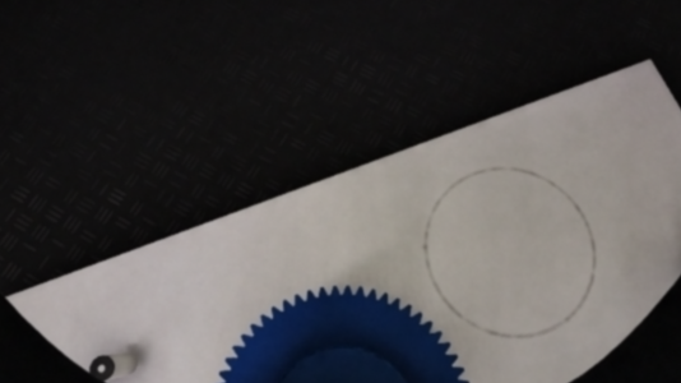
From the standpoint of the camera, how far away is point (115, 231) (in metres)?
0.195

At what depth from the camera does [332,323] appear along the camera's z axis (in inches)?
4.88

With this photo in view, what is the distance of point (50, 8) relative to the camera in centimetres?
22.0

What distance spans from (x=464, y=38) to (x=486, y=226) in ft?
0.272

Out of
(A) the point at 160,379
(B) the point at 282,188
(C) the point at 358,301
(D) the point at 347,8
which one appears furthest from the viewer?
(D) the point at 347,8

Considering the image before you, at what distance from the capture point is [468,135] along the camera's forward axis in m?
0.197

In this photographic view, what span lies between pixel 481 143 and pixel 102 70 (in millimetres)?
159

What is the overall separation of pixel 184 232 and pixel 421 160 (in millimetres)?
94

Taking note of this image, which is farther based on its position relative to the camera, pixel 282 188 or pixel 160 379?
pixel 282 188

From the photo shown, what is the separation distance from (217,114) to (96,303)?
84 millimetres

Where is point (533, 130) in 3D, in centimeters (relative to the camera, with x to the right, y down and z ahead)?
(7.6, -2.4, 19.7)

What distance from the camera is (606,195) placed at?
19.0cm

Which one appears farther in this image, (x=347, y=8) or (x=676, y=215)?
(x=347, y=8)

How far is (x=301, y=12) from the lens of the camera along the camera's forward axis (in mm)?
219

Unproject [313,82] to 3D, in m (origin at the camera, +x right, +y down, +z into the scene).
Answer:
(-0.011, -0.045, 0.210)

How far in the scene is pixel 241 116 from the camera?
20.7cm

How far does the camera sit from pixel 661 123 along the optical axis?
198 mm

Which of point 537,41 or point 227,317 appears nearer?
point 227,317

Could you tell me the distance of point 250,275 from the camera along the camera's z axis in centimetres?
18.4

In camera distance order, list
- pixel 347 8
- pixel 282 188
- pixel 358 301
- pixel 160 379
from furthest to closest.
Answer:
1. pixel 347 8
2. pixel 282 188
3. pixel 160 379
4. pixel 358 301

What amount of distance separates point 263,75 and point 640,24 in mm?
164

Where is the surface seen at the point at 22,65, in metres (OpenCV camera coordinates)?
(-0.133, -0.053, 0.213)

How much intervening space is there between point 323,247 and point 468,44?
10.7 centimetres
